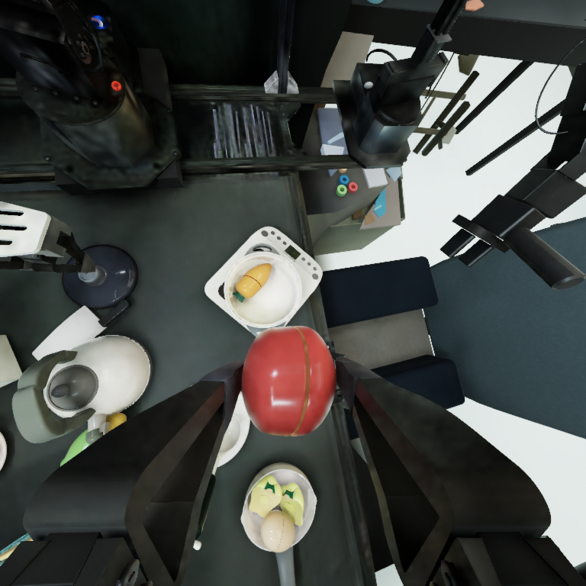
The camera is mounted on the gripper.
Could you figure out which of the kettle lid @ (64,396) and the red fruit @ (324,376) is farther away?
the kettle lid
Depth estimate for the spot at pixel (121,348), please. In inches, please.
11.8 in
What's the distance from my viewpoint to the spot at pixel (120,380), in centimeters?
28.1 cm
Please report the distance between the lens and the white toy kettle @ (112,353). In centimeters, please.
28.6 cm
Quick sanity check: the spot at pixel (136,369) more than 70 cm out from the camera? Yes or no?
no
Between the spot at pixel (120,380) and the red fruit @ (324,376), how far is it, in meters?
0.339 m
